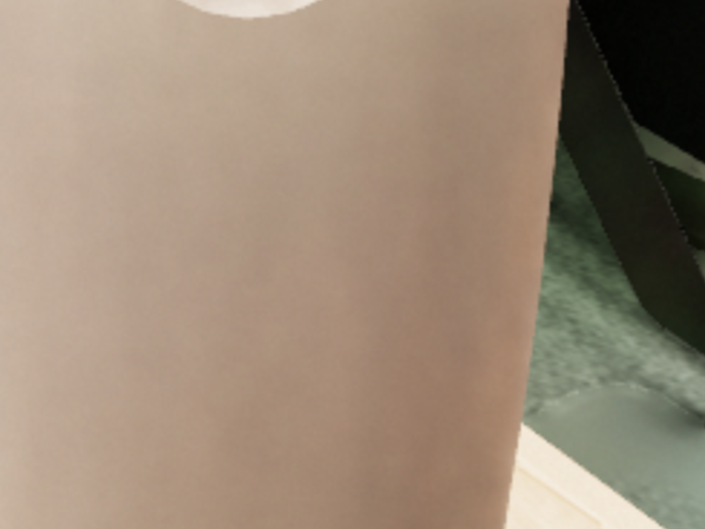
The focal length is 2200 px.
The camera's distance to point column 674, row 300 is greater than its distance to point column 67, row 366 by 1560 millimeters.
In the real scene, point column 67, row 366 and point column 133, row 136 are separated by 11 millimeters, point to point.
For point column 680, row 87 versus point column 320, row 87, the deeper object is point column 680, row 87.
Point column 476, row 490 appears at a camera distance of 96 millimeters.
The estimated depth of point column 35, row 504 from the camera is 94 millimeters.
